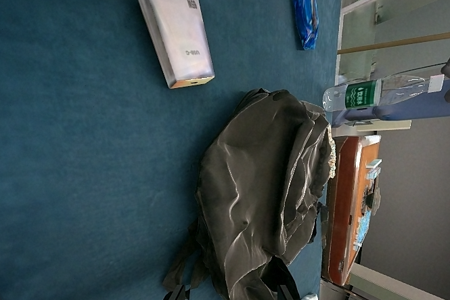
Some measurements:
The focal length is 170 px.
Prompt: I need the distance between the fingertips and the spot at column 208, row 166. Use cm.
Response: approx. 12.5 centimeters

Prompt: How far do I need to slide sideways to line up with the backpack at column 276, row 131? Use cm.
Response: 6.5 centimeters to the right

Prompt: My fingers vs the spot at column 204, row 219: how far apart, left to right? Use cm.
Response: 2.9 centimeters to the left

Prompt: depth from camera for the backpack
Use cm.
Response: approx. 24.1 centimeters

Prompt: State the gripper-frame displacement from the fingertips to the spot at column 245, row 211. Use cm.
Response: 2.0 centimeters to the right; 6.4 centimeters up; 8.1 centimeters forward

Prompt: How far is the spot at column 204, row 219 beyond where the jaws currently end, along the gripper axis? Use cm.
Response: approx. 1.3 centimeters

